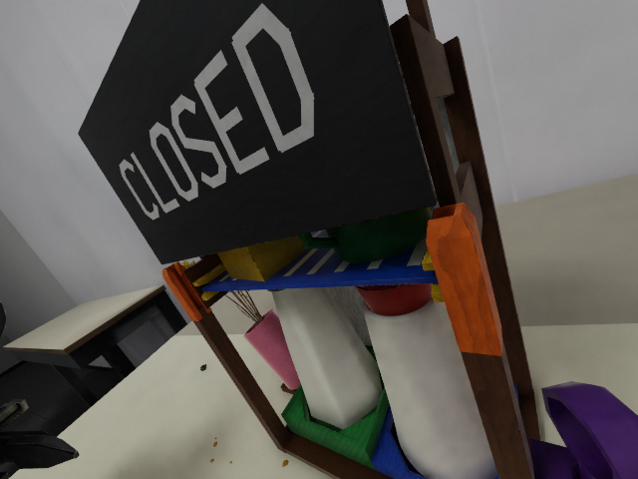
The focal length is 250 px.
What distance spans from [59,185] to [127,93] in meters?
1.75

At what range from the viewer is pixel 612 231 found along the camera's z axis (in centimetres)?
35.6

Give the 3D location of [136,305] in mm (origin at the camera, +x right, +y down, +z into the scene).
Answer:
(-879, 319, 1207)

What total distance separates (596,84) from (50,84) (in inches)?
66.69

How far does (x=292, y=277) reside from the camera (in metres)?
0.15

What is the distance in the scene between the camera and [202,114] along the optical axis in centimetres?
10.4

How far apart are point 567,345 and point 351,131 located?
0.31m

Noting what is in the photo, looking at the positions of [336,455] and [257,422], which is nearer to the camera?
[336,455]

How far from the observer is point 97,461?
0.35 meters

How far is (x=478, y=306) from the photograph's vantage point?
0.08 m

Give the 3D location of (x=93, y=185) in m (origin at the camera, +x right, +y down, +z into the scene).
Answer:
(-1.071, -0.258, 1.191)

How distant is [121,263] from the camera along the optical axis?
1422 mm

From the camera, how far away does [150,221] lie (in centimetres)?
17.4

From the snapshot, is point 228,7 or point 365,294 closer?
point 228,7

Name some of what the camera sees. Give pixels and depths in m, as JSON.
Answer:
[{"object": "sign board", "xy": [305, 133], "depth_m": 0.084}, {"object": "flower bouquet", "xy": [258, 320], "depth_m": 0.340}, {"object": "blue striped panel", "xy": [303, 270], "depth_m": 0.156}]

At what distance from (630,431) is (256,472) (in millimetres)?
290

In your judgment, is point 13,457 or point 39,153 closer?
point 13,457

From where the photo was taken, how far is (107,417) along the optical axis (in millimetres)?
435
